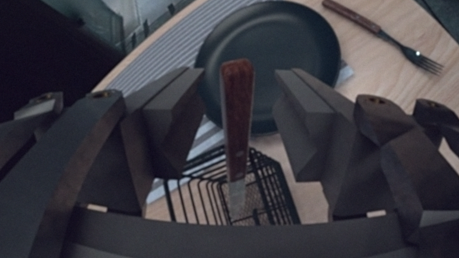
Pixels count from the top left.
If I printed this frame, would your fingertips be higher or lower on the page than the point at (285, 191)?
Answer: higher
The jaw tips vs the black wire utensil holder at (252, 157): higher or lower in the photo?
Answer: higher
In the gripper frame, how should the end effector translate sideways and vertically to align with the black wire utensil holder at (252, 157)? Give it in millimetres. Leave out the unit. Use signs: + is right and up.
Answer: +9, -57
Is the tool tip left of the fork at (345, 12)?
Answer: yes
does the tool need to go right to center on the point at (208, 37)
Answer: no
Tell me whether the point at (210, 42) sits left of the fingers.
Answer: yes
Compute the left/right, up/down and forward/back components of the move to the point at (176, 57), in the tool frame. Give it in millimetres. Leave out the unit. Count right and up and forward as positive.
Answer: -117, -21, +310
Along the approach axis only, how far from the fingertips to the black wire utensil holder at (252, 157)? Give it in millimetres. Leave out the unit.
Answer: 34
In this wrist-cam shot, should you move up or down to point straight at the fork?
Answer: up
